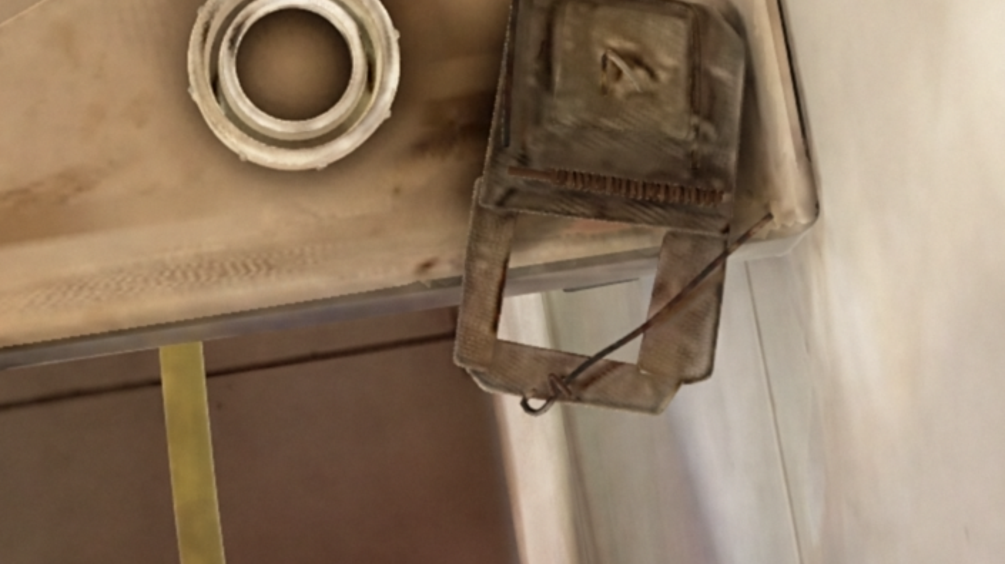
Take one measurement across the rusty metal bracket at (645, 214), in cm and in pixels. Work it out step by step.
Real size ≈ 6.4 cm
Opposite edges: (476, 181), (752, 236)
Apparent size = √((752 − 476)² + (236 − 181)²) = 281 px
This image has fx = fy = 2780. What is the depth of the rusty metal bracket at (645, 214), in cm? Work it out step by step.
Distance from the camera = focal length × real size / apparent size = 2780 × 6.4 / 281 = 63.3 cm
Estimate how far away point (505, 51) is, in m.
0.638
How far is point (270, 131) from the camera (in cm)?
64.0
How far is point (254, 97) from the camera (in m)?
0.653
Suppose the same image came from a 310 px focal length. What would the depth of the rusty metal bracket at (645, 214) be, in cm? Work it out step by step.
Distance from the camera = focal length × real size / apparent size = 310 × 6.4 / 281 = 7.1 cm
